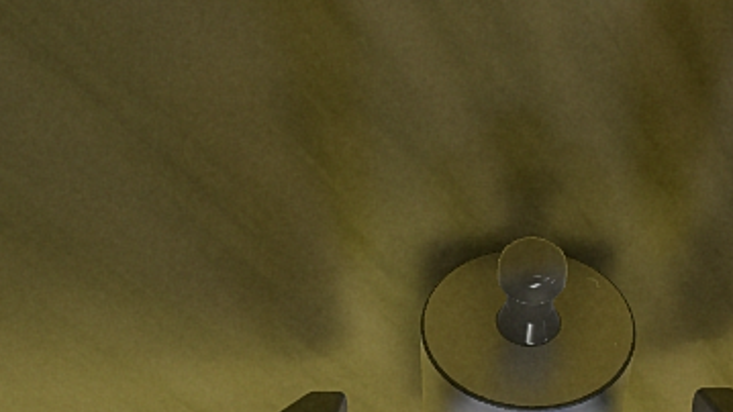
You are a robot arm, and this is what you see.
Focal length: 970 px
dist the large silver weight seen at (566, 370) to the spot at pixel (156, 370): 57 mm
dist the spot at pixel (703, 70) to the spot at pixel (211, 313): 65 mm
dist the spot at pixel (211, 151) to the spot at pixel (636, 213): 47 mm
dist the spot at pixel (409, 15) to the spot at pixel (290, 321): 46 mm
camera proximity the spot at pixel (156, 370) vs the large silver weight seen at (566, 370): the large silver weight seen at (566, 370)
